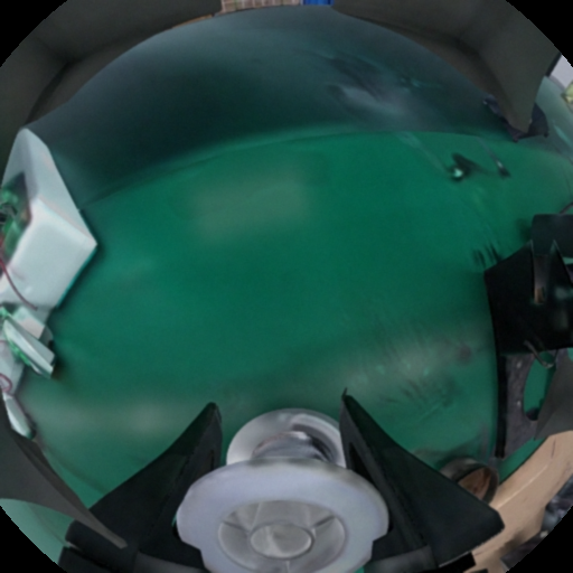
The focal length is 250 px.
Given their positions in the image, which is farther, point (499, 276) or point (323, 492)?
point (499, 276)

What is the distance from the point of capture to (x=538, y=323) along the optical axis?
94 mm

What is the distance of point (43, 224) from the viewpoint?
11.6 cm

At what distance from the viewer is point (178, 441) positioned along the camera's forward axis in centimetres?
6.2

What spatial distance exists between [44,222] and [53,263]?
0.037 m

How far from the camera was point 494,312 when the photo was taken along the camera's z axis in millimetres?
138

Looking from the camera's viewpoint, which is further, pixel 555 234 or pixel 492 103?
pixel 492 103

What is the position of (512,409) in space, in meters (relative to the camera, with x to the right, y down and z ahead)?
(0.172, 0.094, 0.117)

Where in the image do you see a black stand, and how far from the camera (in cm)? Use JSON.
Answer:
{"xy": [534, 326], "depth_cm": 9.8}

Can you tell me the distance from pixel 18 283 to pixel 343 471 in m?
0.237

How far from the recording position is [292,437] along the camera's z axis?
0.326 ft

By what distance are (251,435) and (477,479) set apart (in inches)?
6.65

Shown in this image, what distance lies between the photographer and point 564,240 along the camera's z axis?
108mm

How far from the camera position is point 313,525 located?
0.048 m

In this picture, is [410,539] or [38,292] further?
[38,292]

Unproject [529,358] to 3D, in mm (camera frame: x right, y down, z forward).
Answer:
(195, 58, 125)

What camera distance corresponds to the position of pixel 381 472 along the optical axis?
0.049 metres
